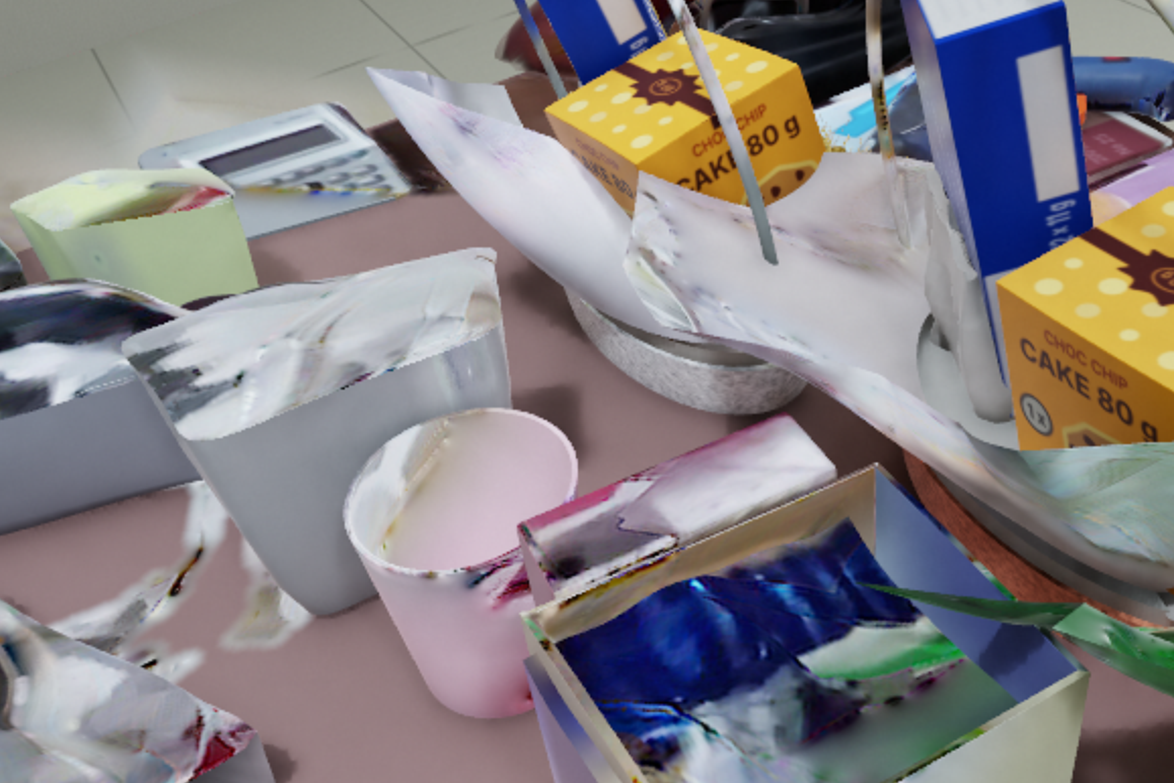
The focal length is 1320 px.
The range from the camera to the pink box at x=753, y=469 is 44.3 centimetres.
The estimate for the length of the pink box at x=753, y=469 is 10.6 centimetres.
